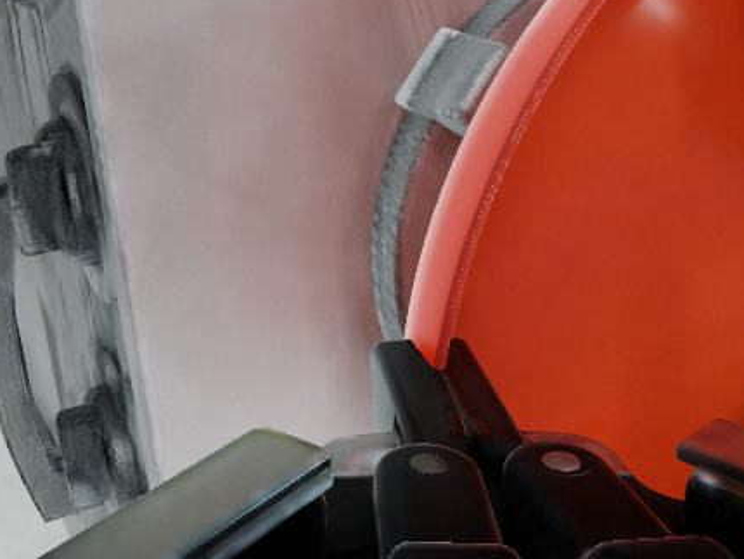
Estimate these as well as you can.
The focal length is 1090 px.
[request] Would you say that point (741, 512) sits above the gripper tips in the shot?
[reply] No.
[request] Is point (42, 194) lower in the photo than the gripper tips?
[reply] No.
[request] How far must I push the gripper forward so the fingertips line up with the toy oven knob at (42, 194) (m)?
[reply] To be level with the toy oven knob at (42, 194), the gripper must still advance 0.108 m.
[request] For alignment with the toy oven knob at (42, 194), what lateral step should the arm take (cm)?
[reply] For the fingers to line up with the toy oven knob at (42, 194), the hand should shift 7.4 cm left.
